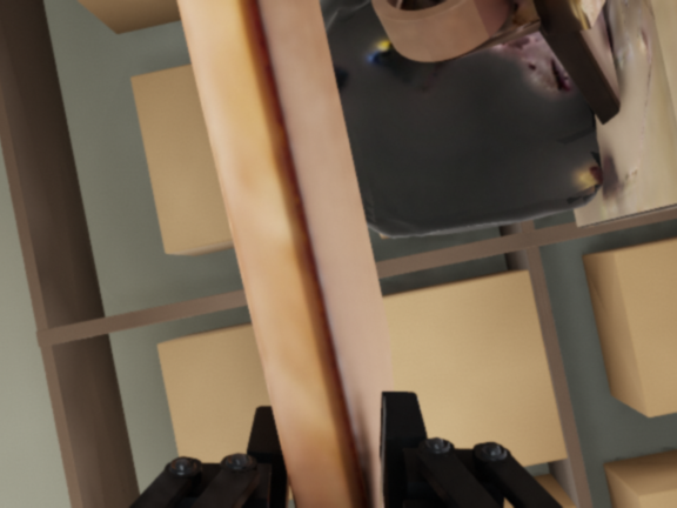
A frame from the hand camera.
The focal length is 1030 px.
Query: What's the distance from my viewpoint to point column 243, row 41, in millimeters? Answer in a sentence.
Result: Seen from the camera, point column 243, row 41 lies at a depth of 177 millimetres.
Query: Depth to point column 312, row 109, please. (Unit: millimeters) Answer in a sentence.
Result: Along the camera's viewing axis, point column 312, row 109 is 263 millimetres out.
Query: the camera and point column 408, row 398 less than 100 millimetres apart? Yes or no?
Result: No.
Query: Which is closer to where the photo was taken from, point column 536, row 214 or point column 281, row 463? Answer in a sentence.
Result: Point column 536, row 214 and point column 281, row 463 differ in depth, and the closer of them is point column 281, row 463.
